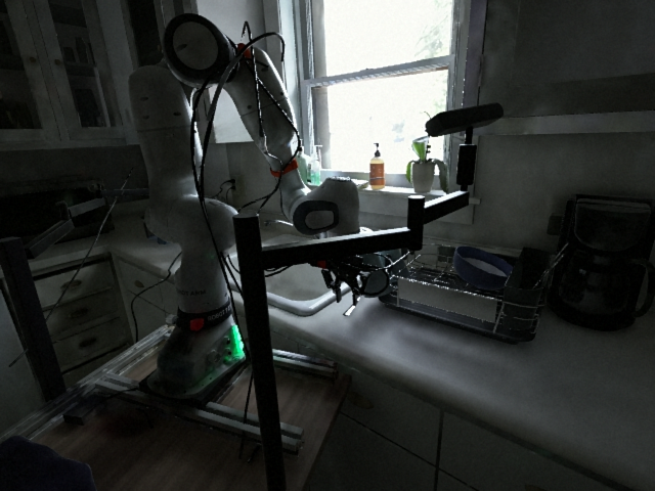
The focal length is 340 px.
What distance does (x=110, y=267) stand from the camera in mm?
1668

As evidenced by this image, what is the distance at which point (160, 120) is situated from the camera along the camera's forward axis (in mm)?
605

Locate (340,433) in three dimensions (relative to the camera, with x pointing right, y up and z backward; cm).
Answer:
(3.5, -51.4, -92.0)

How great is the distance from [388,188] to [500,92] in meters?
0.653

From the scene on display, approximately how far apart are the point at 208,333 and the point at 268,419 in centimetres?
30.7

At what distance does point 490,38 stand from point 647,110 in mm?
326

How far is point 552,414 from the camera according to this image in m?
0.593

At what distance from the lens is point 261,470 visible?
600 mm

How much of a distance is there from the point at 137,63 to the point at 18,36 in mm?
488

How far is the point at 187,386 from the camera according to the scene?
2.314 ft

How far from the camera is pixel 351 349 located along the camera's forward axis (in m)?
0.801

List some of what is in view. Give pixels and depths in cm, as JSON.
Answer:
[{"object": "blue bowl", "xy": [481, 281], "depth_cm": 89.2}, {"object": "soap bottle", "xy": [380, 165], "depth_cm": 132.3}, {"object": "coffee maker", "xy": [600, 297], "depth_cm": 80.0}, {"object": "drawer", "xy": [102, 307], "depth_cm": 171.8}, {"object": "dish rack cutlery holder", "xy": [513, 289], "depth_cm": 72.6}]

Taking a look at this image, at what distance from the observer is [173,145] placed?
62.7 cm

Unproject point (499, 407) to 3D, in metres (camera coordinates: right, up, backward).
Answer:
(0.315, -0.297, -0.615)

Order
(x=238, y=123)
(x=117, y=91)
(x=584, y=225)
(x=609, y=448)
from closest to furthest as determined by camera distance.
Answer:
(x=609, y=448), (x=584, y=225), (x=238, y=123), (x=117, y=91)

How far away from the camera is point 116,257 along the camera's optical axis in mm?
1672

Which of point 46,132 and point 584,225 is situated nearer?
point 584,225

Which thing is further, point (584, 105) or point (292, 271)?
point (292, 271)
